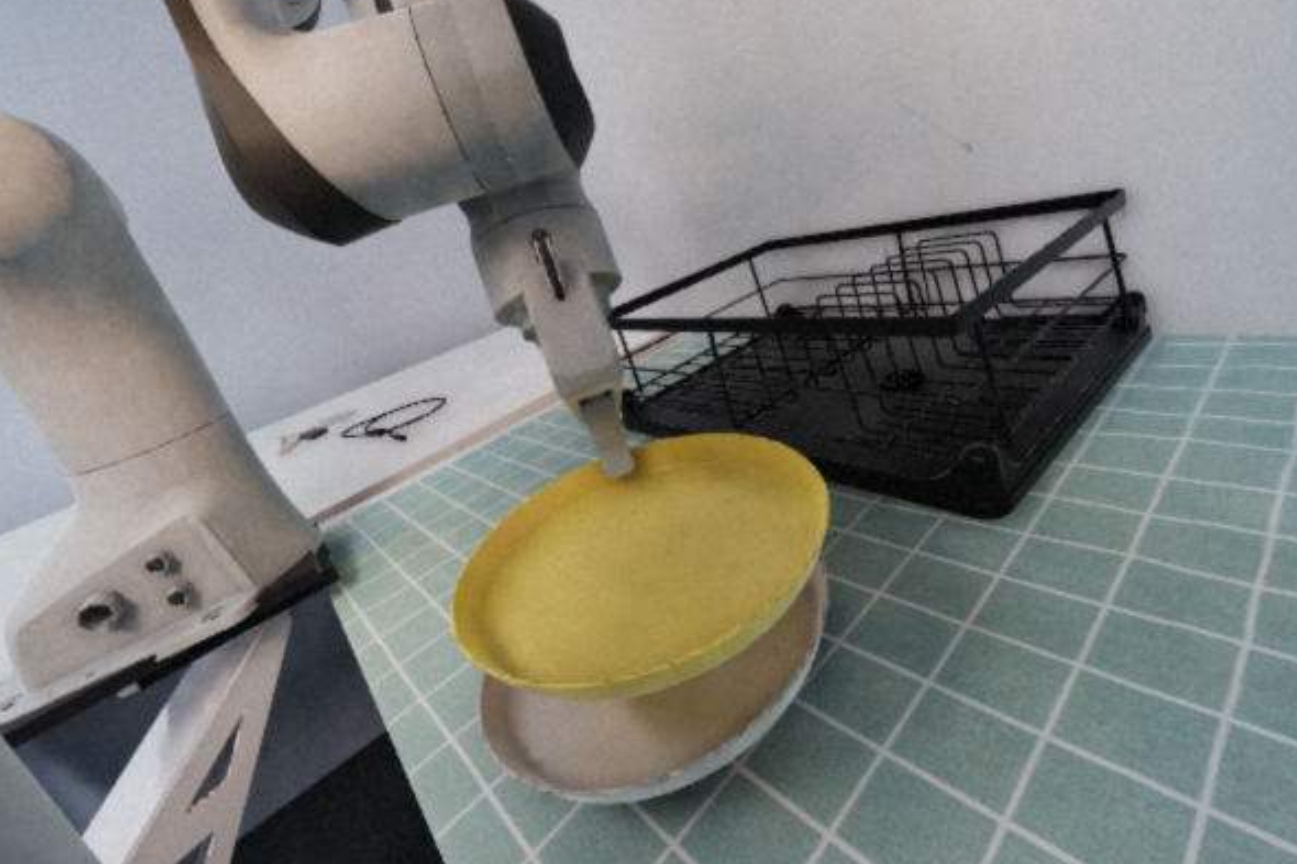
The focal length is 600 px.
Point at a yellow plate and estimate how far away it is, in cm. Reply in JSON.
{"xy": [713, 546], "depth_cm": 30.2}
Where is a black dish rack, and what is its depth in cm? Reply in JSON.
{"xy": [1018, 396], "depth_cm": 47.3}
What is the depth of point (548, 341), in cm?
29.7
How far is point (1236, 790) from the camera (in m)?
0.205
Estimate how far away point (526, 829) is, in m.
0.267
